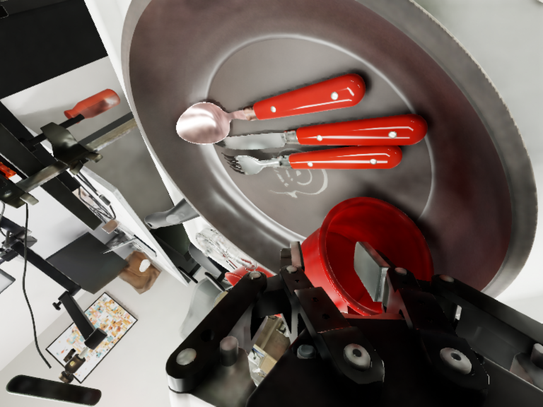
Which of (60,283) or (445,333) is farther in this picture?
(60,283)

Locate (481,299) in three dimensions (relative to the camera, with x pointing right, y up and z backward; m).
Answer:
(0.086, -0.040, -0.095)

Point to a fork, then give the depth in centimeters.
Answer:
(365, 158), 16.2 centimeters

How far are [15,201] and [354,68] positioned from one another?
1.429 ft

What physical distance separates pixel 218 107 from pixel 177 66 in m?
0.04

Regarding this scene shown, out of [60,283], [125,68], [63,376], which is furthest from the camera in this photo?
[60,283]

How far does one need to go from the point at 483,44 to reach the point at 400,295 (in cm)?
11.9

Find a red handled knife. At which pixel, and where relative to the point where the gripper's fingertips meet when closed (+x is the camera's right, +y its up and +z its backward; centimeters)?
(395, 127), offset (3.5, 8.1, 2.7)

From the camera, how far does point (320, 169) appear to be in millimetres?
208

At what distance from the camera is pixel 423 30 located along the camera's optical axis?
2.78 inches

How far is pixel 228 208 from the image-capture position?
33.4 cm

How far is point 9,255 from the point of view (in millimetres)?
709

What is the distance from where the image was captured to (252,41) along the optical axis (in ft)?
0.53

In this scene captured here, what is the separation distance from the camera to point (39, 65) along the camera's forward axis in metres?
0.32

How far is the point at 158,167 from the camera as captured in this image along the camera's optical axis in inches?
14.52

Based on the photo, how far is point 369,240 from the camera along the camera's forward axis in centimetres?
23.2

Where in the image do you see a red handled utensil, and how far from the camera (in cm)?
[196, 128], 24.7 cm

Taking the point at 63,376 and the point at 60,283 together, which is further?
the point at 60,283

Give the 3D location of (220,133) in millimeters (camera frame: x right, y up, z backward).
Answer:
(-54, 73, -243)

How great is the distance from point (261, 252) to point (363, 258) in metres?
0.20
